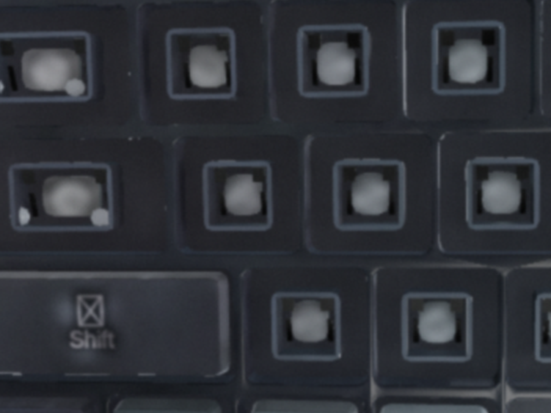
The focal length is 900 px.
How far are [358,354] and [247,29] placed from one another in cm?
5.1

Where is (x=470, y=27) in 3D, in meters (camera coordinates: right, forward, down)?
(0.027, 0.124, -0.025)

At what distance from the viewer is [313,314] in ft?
0.440

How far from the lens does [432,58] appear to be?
125 millimetres

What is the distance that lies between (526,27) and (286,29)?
0.035m

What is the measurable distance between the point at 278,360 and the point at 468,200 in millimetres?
38

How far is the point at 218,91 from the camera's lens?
0.136 metres

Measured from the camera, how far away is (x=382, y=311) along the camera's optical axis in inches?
5.24

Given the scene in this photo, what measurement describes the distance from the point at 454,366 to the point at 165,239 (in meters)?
0.048

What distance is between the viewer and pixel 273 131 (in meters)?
0.129

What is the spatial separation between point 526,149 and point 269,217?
0.039 m

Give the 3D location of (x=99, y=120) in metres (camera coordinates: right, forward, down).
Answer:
(-0.026, 0.139, -0.013)

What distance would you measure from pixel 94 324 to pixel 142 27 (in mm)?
44

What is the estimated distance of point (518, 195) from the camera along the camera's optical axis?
12.7 centimetres

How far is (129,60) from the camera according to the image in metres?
0.133

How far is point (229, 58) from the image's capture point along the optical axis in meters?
0.135

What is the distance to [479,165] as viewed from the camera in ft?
0.413

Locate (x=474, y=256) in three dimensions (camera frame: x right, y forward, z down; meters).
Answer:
(0.028, 0.125, 0.007)
